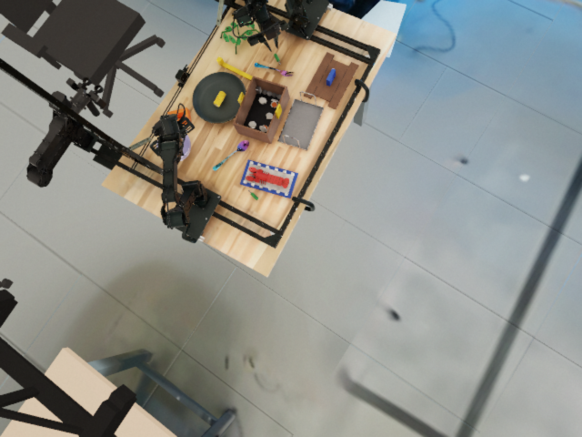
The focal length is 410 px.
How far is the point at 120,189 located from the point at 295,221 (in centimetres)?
80.8

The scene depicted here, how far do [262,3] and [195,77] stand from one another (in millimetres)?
480

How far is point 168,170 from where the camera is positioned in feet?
4.660

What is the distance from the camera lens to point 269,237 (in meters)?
1.719

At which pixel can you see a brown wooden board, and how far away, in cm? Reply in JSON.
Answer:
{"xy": [332, 70], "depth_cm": 179.4}

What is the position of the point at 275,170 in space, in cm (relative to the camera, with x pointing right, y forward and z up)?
(-6.5, 177.7, 20.6)

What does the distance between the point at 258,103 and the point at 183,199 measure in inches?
23.83

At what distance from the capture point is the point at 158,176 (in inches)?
72.90

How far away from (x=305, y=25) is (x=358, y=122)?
0.847 m

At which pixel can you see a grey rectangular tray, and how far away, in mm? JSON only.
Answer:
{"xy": [301, 119], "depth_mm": 1825}

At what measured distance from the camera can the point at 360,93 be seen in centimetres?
182.3

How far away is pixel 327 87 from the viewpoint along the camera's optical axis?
1.830 meters

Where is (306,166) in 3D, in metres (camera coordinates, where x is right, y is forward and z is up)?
(0.065, 1.786, 0.227)

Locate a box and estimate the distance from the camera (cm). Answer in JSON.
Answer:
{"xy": [256, 86], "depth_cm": 183.5}

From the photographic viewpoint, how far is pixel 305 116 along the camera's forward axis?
71.92 inches

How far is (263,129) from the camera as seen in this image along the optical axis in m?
1.802

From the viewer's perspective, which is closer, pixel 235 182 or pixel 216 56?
pixel 235 182

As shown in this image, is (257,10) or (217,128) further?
(217,128)

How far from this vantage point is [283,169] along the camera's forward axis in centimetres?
178.5

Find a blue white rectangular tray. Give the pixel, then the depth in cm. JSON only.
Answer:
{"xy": [283, 173], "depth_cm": 177.7}
